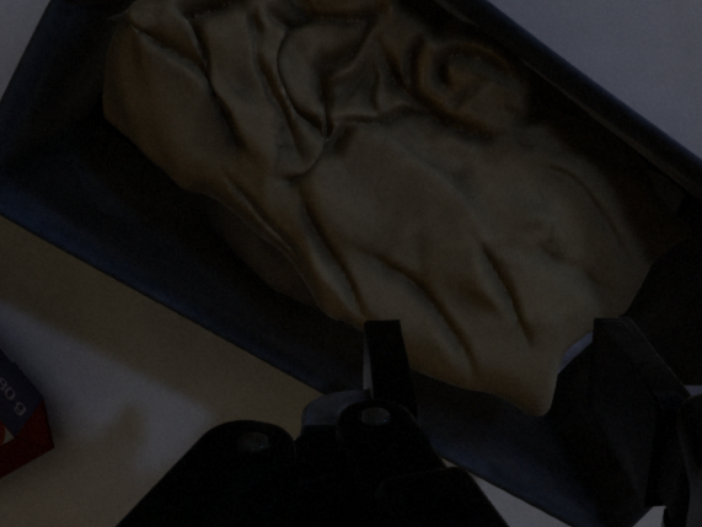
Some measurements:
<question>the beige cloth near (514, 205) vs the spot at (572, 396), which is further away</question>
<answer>the spot at (572, 396)</answer>
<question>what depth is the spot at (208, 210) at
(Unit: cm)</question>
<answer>37.1 cm</answer>
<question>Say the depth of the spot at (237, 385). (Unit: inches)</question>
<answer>17.4 in</answer>
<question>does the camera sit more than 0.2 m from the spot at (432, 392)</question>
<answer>yes</answer>
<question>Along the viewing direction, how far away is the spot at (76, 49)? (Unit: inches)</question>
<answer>11.6 in</answer>
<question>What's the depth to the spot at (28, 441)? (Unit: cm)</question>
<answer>41.4 cm</answer>
